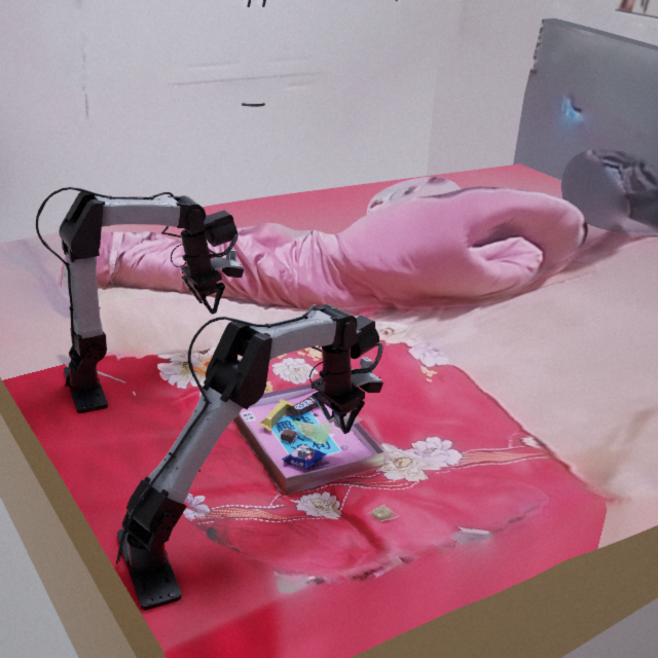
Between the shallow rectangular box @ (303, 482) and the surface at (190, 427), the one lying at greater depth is the shallow rectangular box @ (303, 482).
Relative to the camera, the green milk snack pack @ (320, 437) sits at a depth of 1.8 meters.
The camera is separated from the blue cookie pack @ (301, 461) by 1.7 meters.
